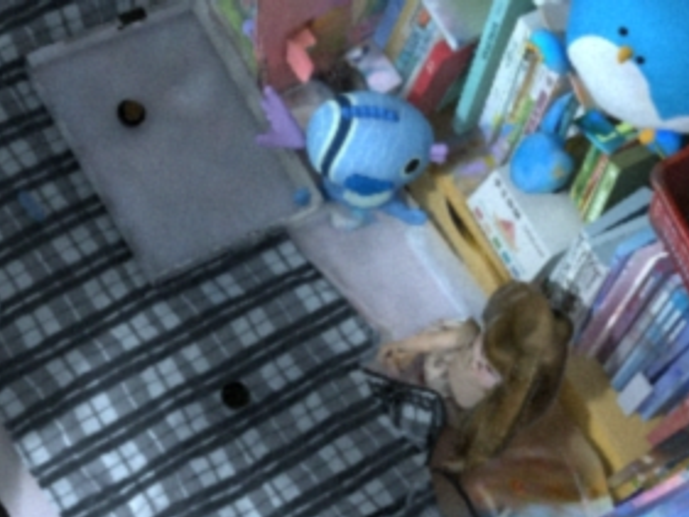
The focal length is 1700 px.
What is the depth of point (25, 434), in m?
1.83
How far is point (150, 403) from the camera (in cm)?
188.2
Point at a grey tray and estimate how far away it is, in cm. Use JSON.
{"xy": [197, 79], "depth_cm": 200.8}
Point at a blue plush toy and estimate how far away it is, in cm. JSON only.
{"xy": [354, 167], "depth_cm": 188.4}
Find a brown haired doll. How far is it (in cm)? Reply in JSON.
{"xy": [521, 339], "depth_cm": 181.1}
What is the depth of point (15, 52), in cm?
193.7
